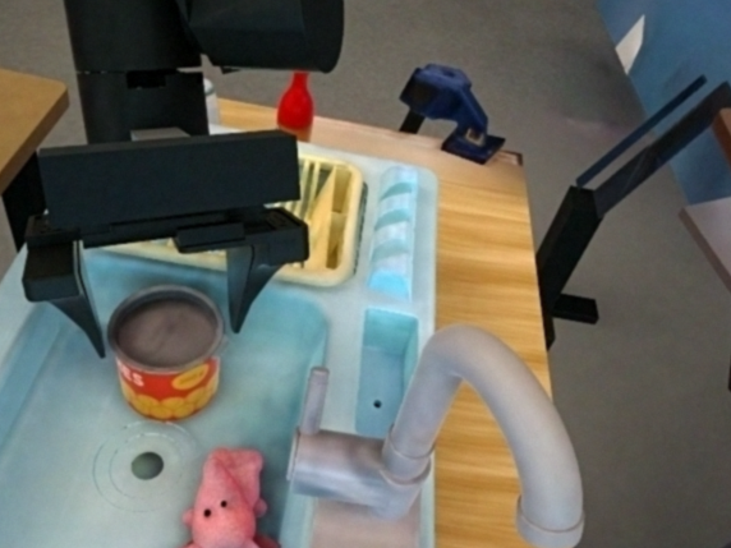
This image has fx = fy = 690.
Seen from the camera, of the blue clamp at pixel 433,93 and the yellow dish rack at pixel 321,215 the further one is the blue clamp.
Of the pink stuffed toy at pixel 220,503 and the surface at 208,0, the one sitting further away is the pink stuffed toy at pixel 220,503.
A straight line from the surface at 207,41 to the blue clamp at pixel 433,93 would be 44.3 cm long.
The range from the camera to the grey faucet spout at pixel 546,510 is 21.0 cm.
